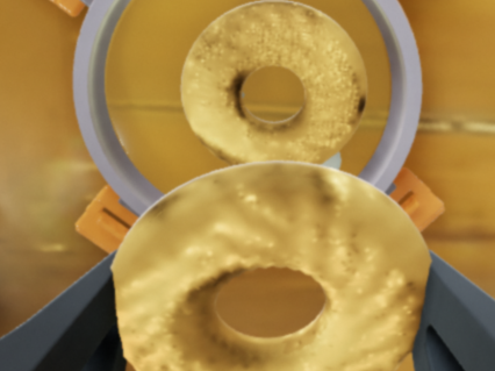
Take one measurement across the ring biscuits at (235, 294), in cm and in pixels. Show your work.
Real size ≈ 5.7 cm
Opposite edges: (116, 310), (428, 269)
Size in the image = sqrt((428 - 116)^2 + (310 - 269)^2) = 315 px
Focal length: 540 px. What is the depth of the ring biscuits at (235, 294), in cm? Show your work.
Distance = focal length * real size / size in the image = 540 * 5.7 / 315 = 9.8 cm
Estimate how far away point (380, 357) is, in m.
0.107
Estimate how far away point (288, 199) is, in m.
0.089
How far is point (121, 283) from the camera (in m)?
0.097
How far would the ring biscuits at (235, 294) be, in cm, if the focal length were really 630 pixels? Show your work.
Distance = focal length * real size / size in the image = 630 * 5.7 / 315 = 11.4 cm
